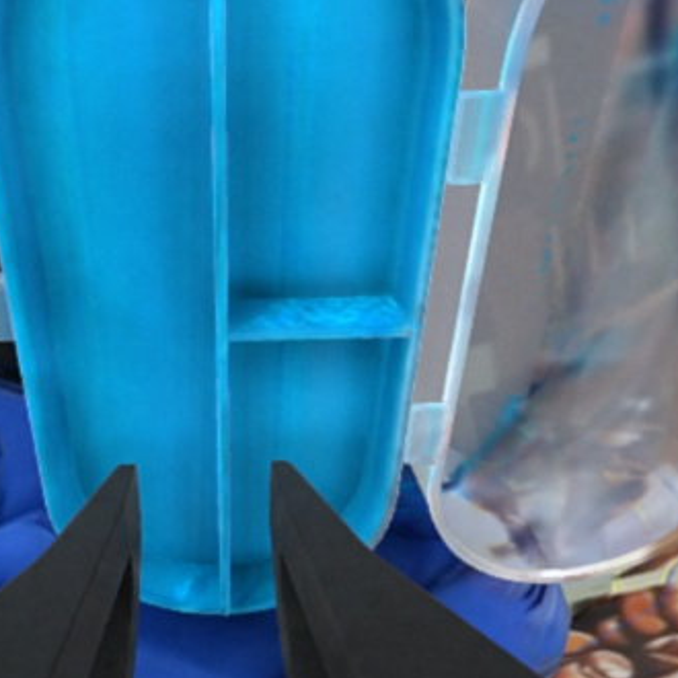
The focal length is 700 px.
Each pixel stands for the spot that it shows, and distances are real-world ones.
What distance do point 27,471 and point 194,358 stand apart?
0.082 metres

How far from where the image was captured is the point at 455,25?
9.6cm

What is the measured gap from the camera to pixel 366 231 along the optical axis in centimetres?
12.0

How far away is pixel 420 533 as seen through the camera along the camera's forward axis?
19.3 centimetres

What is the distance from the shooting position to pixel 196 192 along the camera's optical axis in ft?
0.362

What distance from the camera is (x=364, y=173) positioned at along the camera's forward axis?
4.50 inches

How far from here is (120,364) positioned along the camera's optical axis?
0.407 ft

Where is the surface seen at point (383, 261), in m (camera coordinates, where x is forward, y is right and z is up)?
(0.123, 0.006, 0.013)

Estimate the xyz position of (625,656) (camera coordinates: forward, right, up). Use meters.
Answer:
(0.297, 0.102, -0.120)

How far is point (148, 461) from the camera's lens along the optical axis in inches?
5.39

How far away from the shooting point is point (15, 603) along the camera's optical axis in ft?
0.215

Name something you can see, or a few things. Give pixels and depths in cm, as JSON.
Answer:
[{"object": "blue tray", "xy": [179, 151], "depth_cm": 10.6}]
